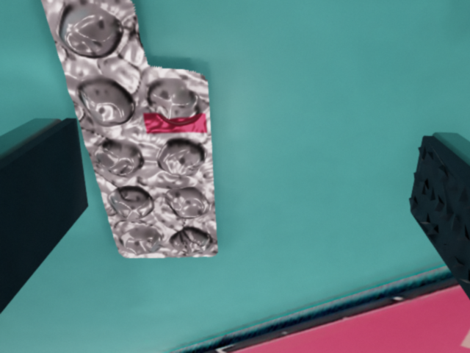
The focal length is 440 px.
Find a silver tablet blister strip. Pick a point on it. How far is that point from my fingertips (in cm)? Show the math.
Where the fingertips would meet: pixel (250, 168), depth ≈ 9.6 cm
Silver tablet blister strip: pixel (109, 80), depth ≈ 11.4 cm
Ahead = object depth - fingertip depth = 11.4 - 9.6 = 1.8 cm
Right of the fingertips ≈ -3.8 cm
Down from the fingertips ≈ -2.3 cm
Straight-line distance = √(ahead² + right² + down²) = √(1.8² + (-3.8)² + (-2.3)²) = 4.8 cm
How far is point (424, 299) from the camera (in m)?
0.18
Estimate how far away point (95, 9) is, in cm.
10.0
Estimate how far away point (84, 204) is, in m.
0.10
